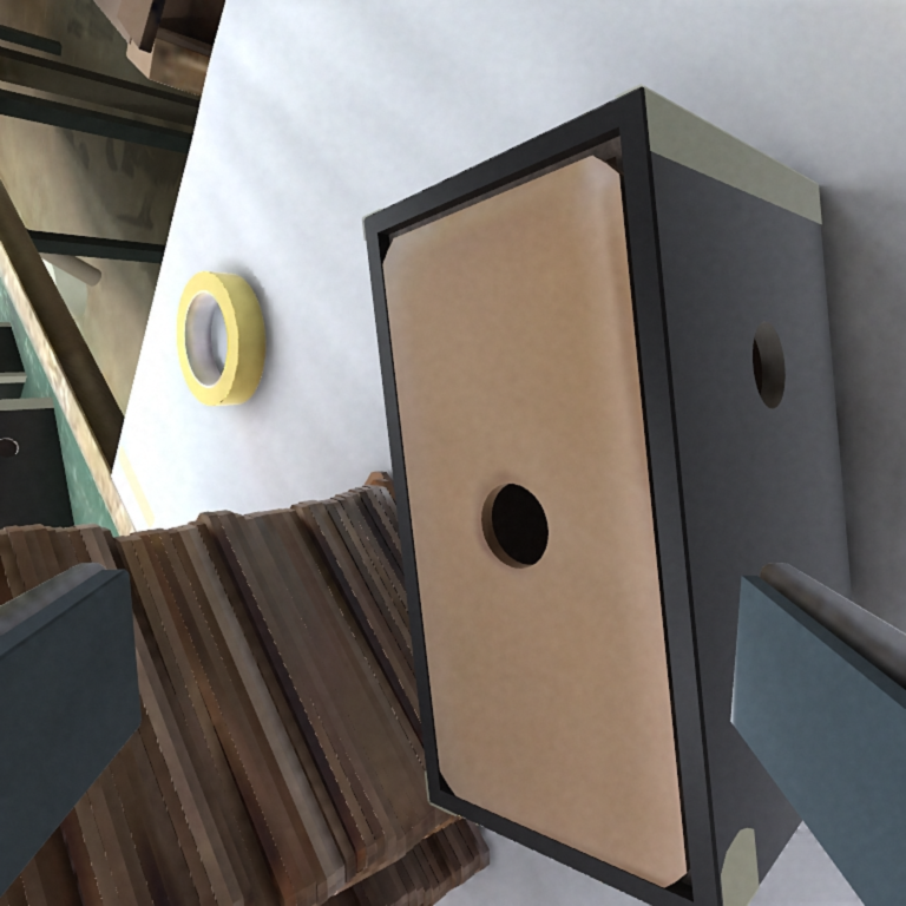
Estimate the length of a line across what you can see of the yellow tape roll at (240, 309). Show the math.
Real size: about 10.6 cm
Edge pixels: (221, 272), (221, 405)
Size in pixels = 405 - 272 = 133 px
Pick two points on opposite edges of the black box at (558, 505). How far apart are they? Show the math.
Real size: about 16.2 cm
Edge pixels: (397, 519), (842, 482)
Size in pixels = sqrt((842 - 397)^2 + (519 - 482)^2) = 447 px
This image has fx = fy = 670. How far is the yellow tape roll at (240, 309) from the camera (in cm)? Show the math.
Depth = focal length * real size / size in pixels = 670 * 10.6 / 133 = 53.4 cm
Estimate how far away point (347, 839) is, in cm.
29.7
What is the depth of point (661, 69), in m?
0.290
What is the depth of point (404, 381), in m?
0.230
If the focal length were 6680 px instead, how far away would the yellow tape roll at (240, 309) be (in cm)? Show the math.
Depth = focal length * real size / size in pixels = 6680 * 10.6 / 133 = 532.4 cm
